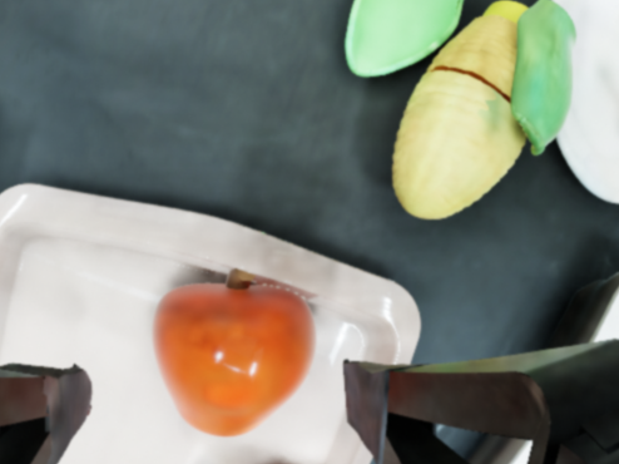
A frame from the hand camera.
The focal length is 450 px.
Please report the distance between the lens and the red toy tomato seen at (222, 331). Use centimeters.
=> About 11.8 cm.
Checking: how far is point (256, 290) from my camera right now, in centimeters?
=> About 13.8 cm.
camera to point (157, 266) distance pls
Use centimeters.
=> About 13.9 cm.
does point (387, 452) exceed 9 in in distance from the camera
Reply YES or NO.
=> NO.
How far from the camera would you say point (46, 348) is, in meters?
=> About 0.136 m.
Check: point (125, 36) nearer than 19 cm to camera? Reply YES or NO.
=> YES.
